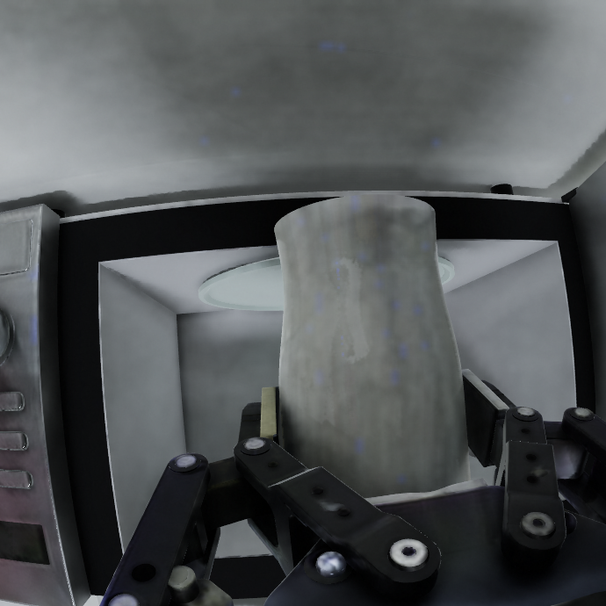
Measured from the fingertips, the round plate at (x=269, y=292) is 203 mm away.
